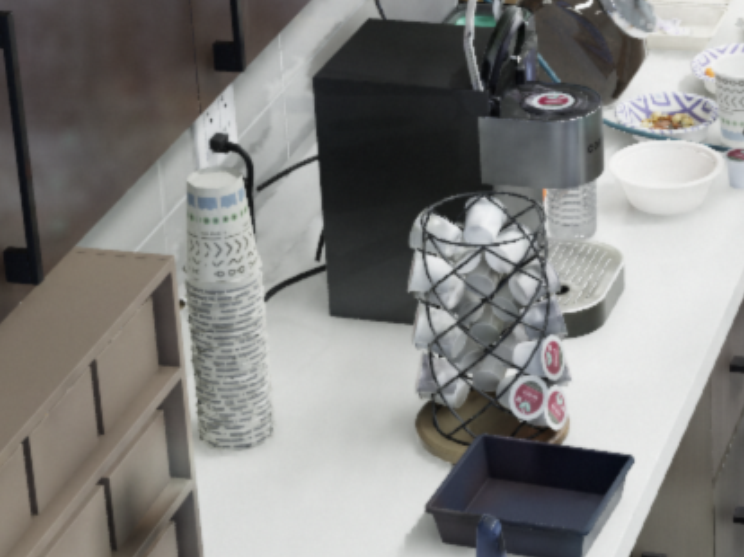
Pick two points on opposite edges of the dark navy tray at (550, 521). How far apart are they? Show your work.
Real size ≈ 19.1 cm
Opposite edges: (440, 483), (614, 511)
Size in the image = √((614 - 440)² + (511 - 483)²) = 176 px
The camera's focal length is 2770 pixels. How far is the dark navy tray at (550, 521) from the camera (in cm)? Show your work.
Distance from the camera = focal length × real size / size in the image = 2770 × 19.1 / 176 = 300.6 cm
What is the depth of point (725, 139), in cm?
392.5
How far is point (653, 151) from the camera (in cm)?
380.5
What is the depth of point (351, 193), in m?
3.401
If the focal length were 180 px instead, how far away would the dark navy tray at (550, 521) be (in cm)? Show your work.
Distance from the camera = focal length × real size / size in the image = 180 × 19.1 / 176 = 19.5 cm
